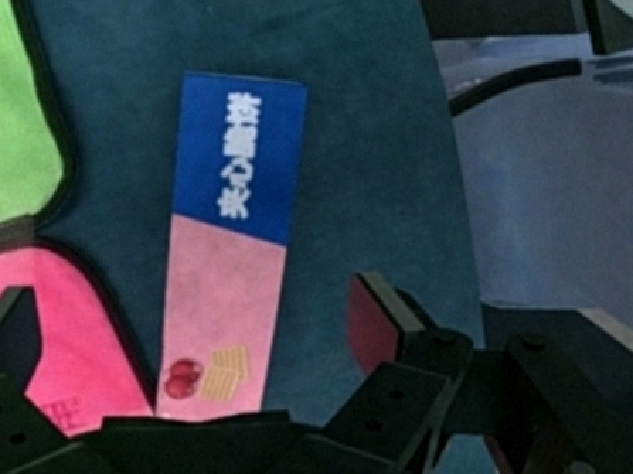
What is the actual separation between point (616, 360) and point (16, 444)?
0.632 meters

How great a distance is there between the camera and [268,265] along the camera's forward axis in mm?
256

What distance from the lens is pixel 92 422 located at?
312mm

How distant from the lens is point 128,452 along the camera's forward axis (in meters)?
0.075

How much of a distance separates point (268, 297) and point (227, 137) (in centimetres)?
7.8

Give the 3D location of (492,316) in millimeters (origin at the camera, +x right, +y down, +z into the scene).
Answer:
(235, 104, 711)

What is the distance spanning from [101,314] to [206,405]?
3.19 inches

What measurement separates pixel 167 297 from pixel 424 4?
1.335 ft

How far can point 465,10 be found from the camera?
17.31 inches

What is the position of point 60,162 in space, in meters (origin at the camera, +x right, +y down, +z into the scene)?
(-0.133, -0.039, 0.264)

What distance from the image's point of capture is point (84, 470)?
0.059 metres

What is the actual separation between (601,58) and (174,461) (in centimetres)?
50.0

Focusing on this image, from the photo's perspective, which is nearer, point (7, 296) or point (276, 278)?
point (7, 296)

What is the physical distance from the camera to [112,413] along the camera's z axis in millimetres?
314

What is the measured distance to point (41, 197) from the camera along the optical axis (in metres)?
0.267

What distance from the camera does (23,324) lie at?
0.397ft

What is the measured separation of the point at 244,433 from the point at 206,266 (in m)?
0.173

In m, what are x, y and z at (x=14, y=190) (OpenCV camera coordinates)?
(-0.159, -0.024, 0.263)

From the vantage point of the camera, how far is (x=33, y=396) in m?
0.301
